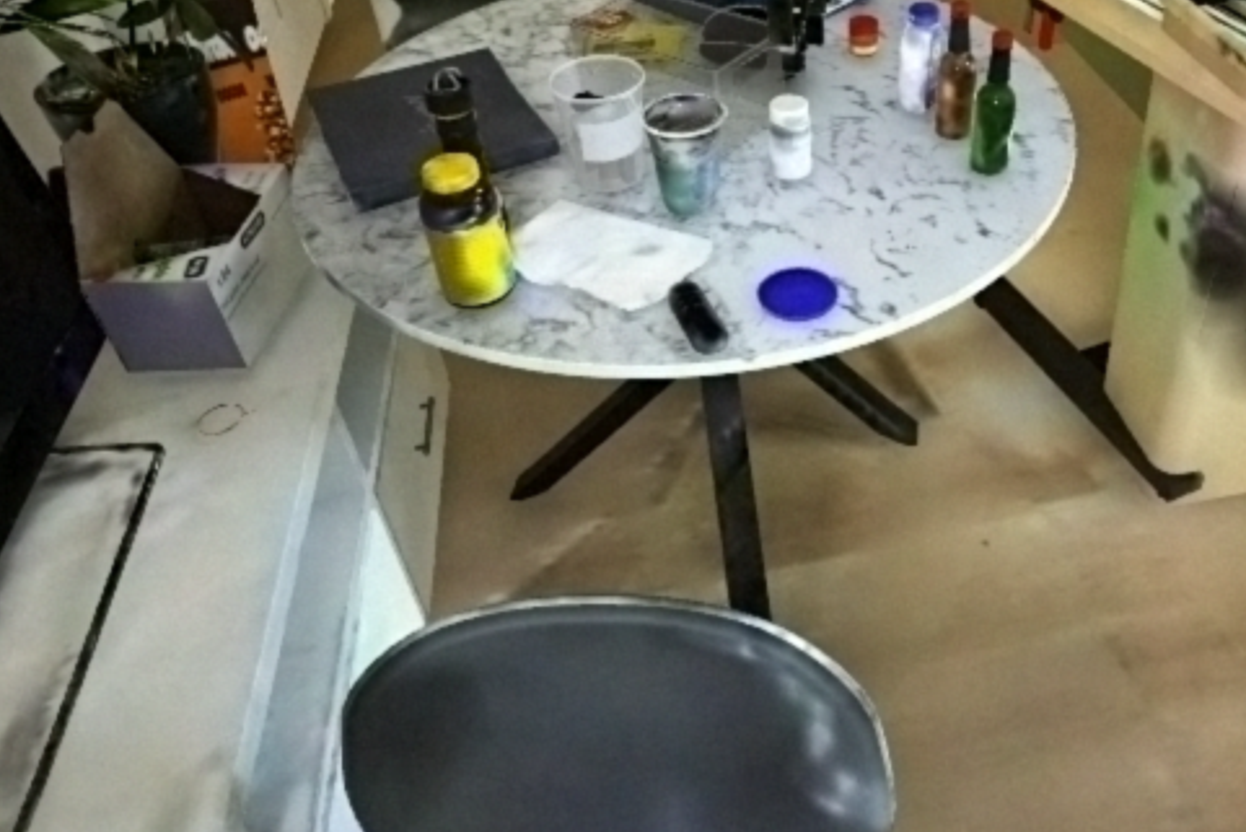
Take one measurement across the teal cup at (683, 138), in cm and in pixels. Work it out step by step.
Actual size ~ 14.6 cm
Opposite edges: (683, 93), (683, 217)
Apparent size = 217 - 93 = 124 px
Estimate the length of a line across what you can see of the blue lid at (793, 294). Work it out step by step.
Actual size ~ 8.9 cm
Opposite edges: (756, 294), (838, 294)
Apparent size = 838 - 756 = 82 px
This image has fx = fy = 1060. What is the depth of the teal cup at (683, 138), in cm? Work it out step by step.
Distance from the camera = focal length * actual size / apparent size = 1060 * 14.6 / 124 = 124.8 cm
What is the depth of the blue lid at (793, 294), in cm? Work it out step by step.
Distance from the camera = focal length * actual size / apparent size = 1060 * 8.9 / 82 = 115.0 cm
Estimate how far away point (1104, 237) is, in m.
2.421
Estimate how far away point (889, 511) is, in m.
1.826
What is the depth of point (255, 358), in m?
1.317
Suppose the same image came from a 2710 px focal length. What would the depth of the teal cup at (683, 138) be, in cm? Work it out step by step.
Distance from the camera = focal length * actual size / apparent size = 2710 * 14.6 / 124 = 319.1 cm
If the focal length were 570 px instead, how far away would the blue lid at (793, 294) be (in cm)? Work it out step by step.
Distance from the camera = focal length * actual size / apparent size = 570 * 8.9 / 82 = 61.9 cm
